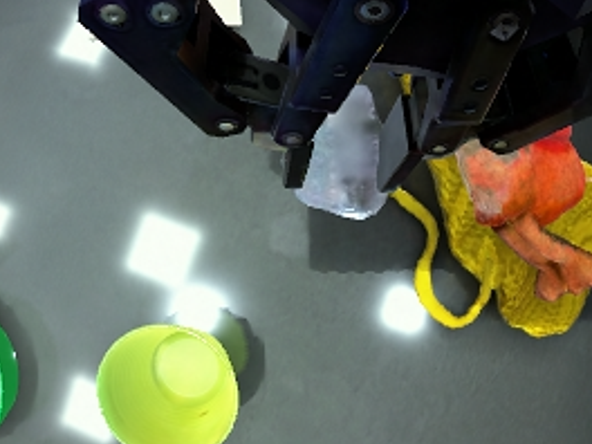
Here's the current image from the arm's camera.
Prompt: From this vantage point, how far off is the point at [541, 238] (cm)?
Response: ~25.0 centimetres

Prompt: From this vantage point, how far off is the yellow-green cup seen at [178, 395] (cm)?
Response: ~29.4 centimetres

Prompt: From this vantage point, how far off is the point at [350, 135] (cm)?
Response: ~16.5 centimetres

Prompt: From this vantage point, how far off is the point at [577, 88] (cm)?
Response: ~9.8 centimetres

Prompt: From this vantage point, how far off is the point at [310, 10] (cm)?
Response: ~8.1 centimetres

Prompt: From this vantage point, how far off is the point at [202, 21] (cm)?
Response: ~10.1 centimetres

